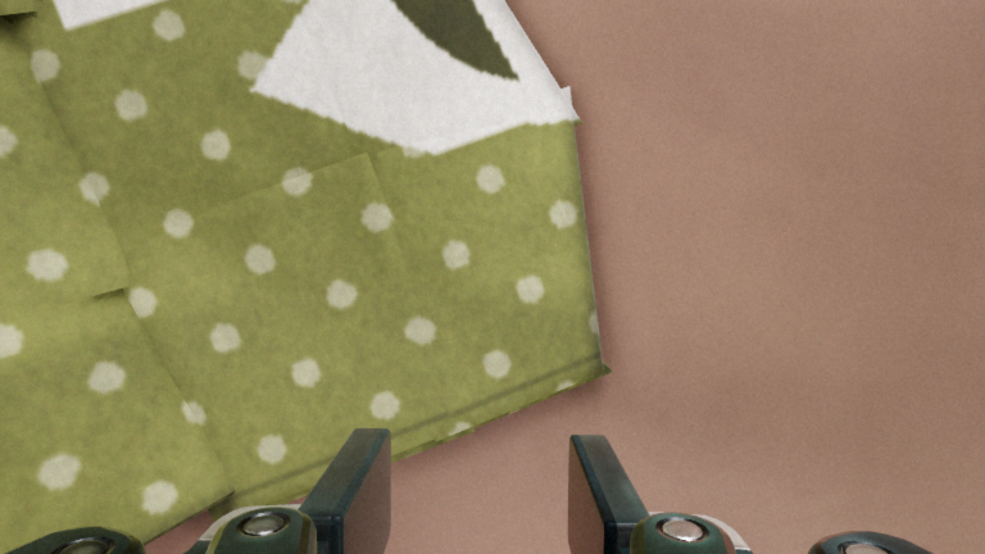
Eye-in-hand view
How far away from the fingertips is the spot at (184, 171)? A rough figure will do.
5 inches
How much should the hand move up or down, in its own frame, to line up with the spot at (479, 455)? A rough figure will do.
down by 1 inch
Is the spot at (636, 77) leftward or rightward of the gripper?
right
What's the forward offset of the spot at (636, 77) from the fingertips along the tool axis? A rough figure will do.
3 inches
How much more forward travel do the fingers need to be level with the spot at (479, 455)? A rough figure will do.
3 inches
